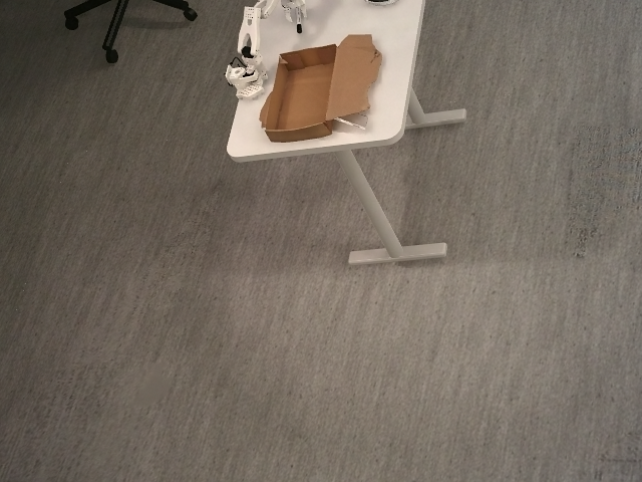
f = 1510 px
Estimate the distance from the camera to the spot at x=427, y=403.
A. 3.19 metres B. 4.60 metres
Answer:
B
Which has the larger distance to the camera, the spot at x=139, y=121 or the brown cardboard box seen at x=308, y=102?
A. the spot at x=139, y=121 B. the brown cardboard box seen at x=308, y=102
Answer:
A
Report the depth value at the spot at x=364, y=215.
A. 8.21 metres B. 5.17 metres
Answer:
B
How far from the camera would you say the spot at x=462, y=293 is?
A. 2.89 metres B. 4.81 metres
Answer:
B
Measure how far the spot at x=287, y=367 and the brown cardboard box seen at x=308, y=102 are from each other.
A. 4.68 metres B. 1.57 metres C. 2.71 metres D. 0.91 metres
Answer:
D
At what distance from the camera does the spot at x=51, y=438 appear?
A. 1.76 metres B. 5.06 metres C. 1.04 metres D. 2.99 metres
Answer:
B
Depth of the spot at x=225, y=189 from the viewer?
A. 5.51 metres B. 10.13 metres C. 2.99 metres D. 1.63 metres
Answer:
A
